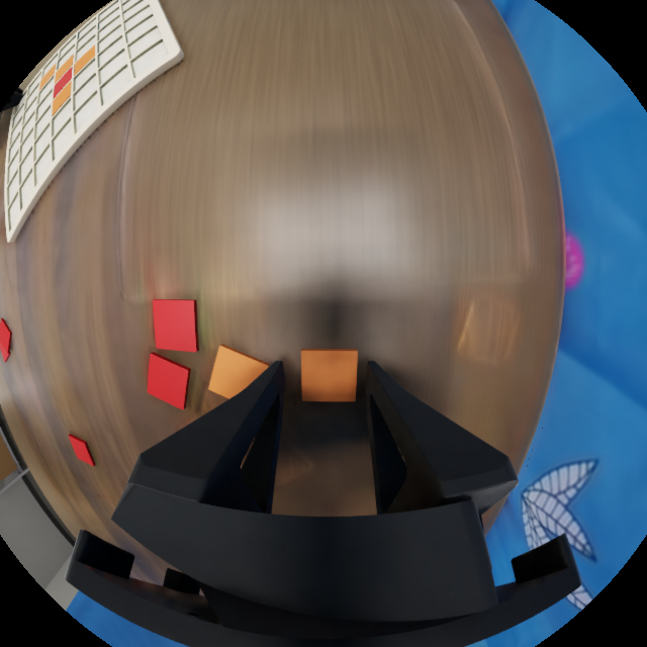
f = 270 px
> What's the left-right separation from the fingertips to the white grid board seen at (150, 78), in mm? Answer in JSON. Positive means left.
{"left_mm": 109}
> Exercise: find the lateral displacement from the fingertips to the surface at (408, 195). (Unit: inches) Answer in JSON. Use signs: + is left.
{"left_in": -1.5}
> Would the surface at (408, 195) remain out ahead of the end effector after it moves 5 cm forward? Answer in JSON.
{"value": false}
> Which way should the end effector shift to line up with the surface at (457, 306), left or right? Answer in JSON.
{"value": "right"}
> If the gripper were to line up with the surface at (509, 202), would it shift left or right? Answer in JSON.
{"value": "right"}
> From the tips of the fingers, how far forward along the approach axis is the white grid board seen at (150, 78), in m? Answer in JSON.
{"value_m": 0.066}
